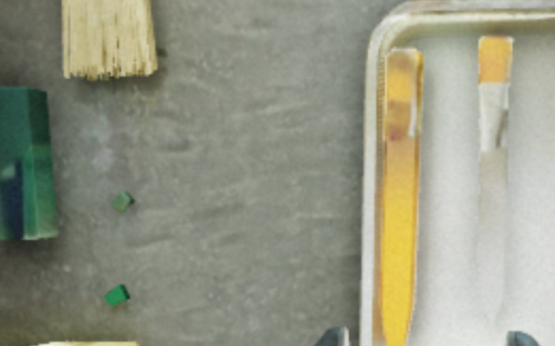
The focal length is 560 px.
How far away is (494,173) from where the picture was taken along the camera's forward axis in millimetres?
160

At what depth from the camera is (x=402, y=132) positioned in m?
0.164

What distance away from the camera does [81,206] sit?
209 mm

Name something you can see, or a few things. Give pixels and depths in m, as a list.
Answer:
- utility knife (400, 183): 0.164 m

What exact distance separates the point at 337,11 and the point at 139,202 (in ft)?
0.300

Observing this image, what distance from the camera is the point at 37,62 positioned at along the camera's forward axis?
0.214 meters

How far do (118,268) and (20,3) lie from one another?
0.095m

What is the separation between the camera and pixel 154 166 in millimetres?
201

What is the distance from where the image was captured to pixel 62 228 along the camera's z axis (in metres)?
0.211

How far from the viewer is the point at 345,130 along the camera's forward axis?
0.181 m

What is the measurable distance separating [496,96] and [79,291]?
0.505ft

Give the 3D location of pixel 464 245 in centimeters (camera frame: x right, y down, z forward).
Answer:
(5.9, 2.3, 16.6)

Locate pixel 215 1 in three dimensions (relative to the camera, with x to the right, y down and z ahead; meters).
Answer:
(-0.017, -0.056, 0.195)

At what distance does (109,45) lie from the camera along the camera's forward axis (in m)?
0.197

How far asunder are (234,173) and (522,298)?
101mm
